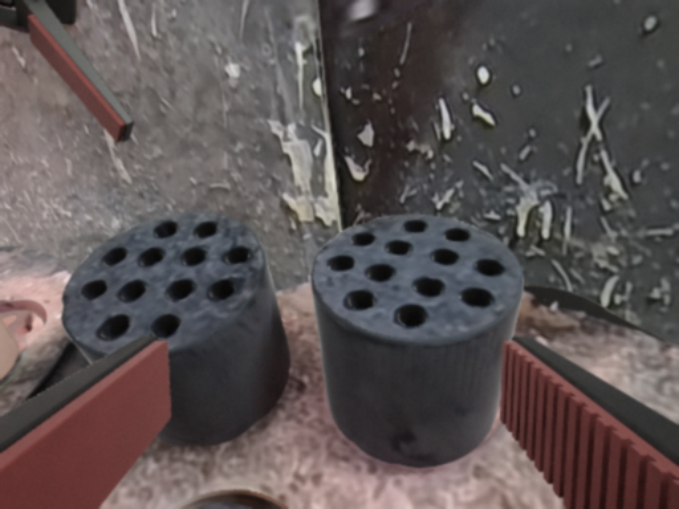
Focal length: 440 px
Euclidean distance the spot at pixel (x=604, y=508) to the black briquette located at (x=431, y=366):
11 centimeters.
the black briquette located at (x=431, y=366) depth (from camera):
18 centimeters.
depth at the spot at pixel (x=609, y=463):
7 centimeters.
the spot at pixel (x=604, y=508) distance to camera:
7 centimeters.
